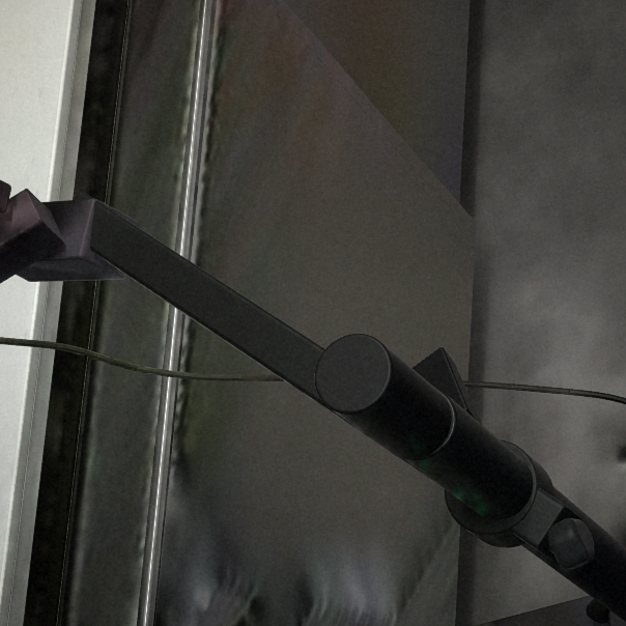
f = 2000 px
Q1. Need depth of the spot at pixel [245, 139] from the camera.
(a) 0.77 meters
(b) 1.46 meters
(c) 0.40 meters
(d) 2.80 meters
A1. (b) 1.46 meters

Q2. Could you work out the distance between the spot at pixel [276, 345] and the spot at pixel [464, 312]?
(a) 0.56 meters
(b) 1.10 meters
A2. (b) 1.10 meters

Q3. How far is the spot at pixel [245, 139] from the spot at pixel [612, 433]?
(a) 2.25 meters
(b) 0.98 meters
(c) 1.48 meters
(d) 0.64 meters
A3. (d) 0.64 meters

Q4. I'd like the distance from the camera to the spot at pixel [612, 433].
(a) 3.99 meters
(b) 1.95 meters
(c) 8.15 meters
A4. (b) 1.95 meters

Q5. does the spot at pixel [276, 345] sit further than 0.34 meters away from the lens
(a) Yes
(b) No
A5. (a) Yes

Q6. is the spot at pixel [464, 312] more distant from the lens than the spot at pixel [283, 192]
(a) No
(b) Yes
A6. (b) Yes

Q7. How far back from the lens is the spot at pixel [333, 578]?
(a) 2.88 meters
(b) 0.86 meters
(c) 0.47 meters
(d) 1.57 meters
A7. (d) 1.57 meters

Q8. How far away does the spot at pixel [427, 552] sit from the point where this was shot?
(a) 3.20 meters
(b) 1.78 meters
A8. (b) 1.78 meters

